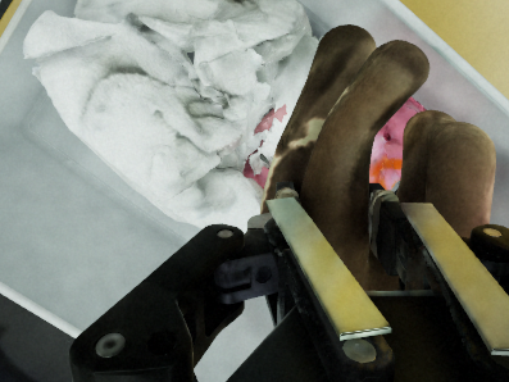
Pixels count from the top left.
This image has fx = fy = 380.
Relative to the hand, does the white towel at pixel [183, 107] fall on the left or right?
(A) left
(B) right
A
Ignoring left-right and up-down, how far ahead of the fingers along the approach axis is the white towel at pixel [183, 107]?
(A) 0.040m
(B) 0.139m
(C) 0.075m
B
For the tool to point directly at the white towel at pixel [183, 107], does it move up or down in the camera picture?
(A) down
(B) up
B
